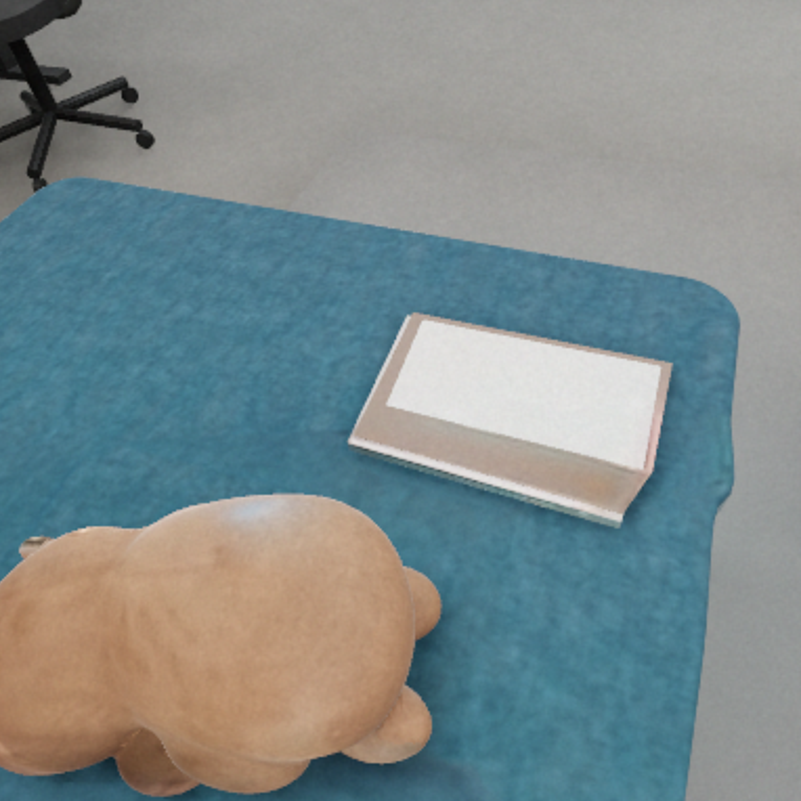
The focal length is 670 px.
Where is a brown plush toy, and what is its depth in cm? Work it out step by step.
Location: (271, 653)
Opposite edges: (184, 507), (196, 785)
Size in pixels = √((196 − 184)² + (785 − 507)²) = 278 px
Real size ≈ 12.2 cm
Depth = focal length × real size / size in pixels = 670 × 12.2 / 278 = 29.4 cm
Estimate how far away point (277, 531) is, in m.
0.297
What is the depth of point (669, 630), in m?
0.366
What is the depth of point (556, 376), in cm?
47.7
